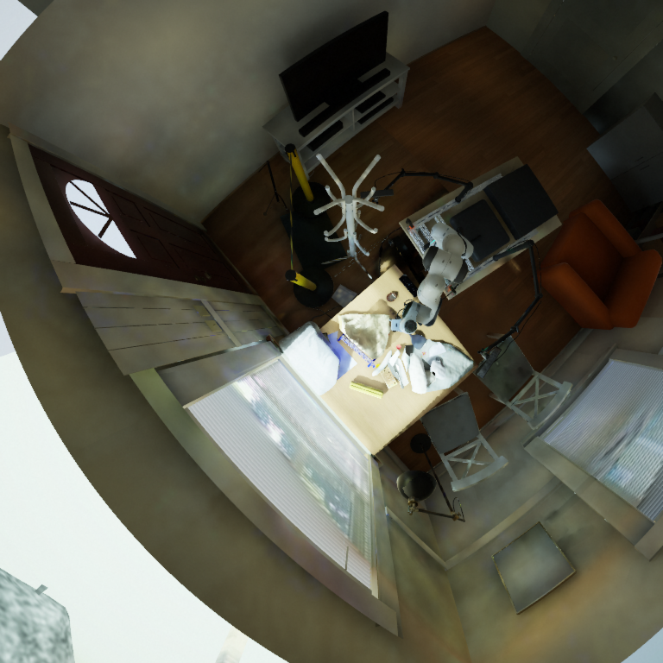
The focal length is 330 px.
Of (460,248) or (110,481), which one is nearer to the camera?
(110,481)

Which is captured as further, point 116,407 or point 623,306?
point 623,306

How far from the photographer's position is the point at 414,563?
4.564 ft

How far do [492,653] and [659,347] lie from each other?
221.6 cm

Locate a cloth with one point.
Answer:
[436, 358]

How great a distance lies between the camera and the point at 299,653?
50.8 cm

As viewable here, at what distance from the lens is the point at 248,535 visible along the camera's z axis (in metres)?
0.744

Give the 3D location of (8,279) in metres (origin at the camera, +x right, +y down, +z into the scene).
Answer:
(-0.830, -0.134, 0.548)

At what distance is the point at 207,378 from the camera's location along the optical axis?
115.4 cm

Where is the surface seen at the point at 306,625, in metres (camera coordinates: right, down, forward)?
(-0.065, 0.749, 0.603)

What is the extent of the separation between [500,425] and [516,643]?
199.4cm

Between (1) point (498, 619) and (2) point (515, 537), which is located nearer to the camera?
(1) point (498, 619)

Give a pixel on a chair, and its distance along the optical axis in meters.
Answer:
(453, 419), 2.346 meters

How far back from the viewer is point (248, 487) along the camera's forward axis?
879 mm

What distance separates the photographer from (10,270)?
22.39 inches

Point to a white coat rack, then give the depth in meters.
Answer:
(350, 213), 1.381 meters

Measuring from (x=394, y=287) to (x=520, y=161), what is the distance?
4.566 ft

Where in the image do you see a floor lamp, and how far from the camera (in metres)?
(421, 483), 1.536 metres

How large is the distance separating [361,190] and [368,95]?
34.78 inches

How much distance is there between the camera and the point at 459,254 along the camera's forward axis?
139.0 cm

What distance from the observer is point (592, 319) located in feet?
7.260
